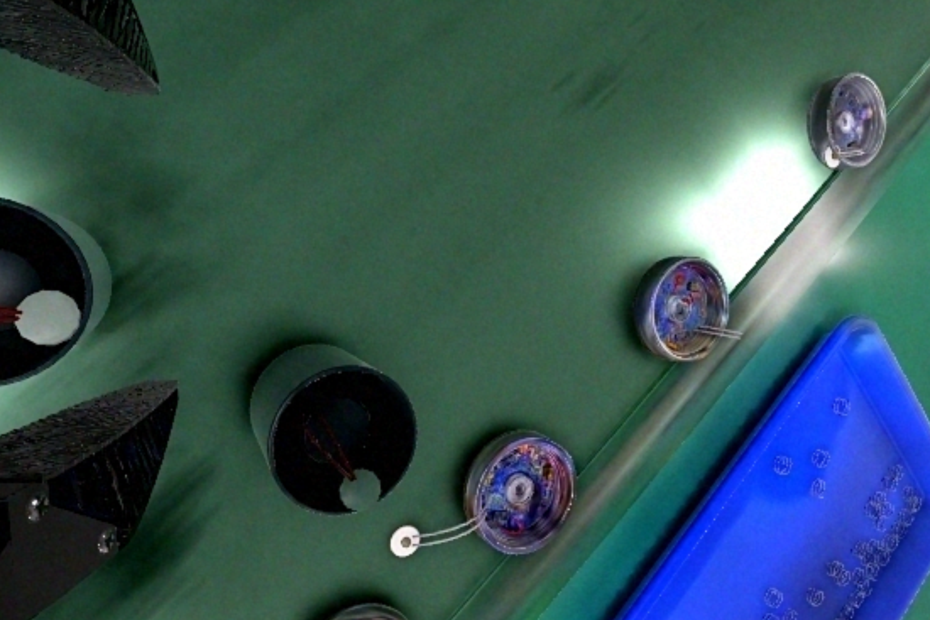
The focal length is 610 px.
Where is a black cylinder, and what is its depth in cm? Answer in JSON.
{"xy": [359, 438], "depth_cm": 26.8}
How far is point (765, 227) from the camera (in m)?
0.44
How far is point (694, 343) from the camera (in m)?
0.41
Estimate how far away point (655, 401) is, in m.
0.40
